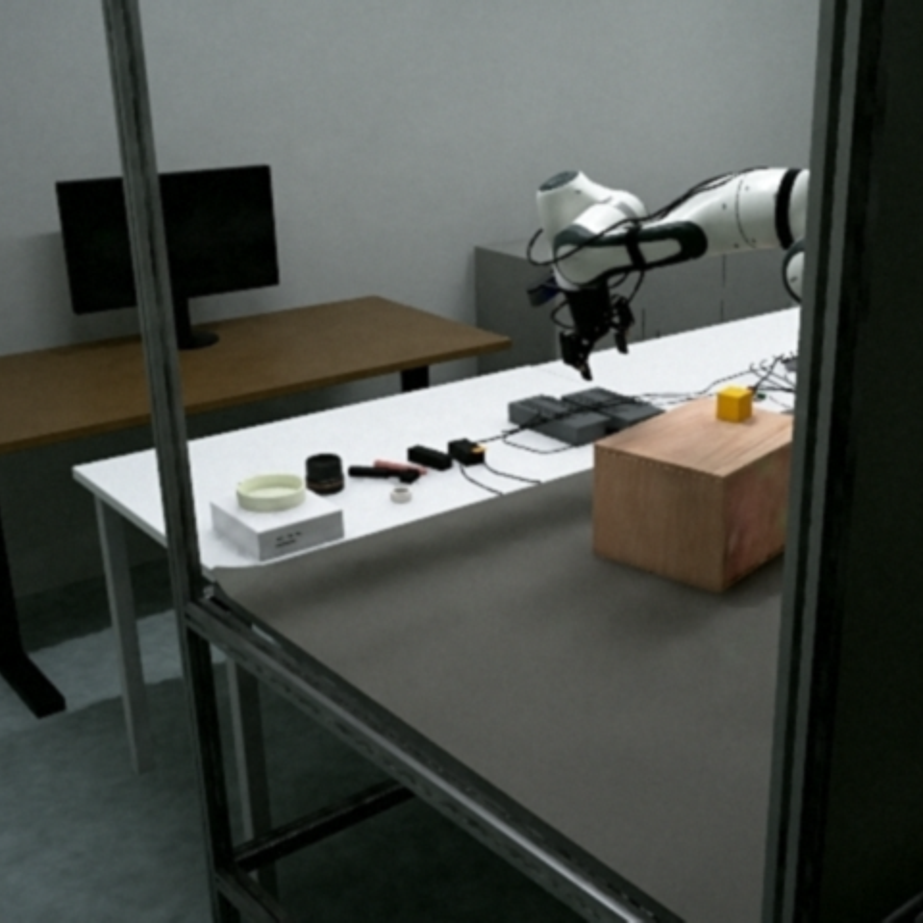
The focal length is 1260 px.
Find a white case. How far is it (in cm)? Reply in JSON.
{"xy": [264, 514], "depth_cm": 224.2}
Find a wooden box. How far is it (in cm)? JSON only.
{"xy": [698, 466], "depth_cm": 204.1}
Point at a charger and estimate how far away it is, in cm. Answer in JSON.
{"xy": [589, 425], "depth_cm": 276.3}
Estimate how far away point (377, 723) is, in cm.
175.0
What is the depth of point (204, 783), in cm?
221.3
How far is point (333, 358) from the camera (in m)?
3.463
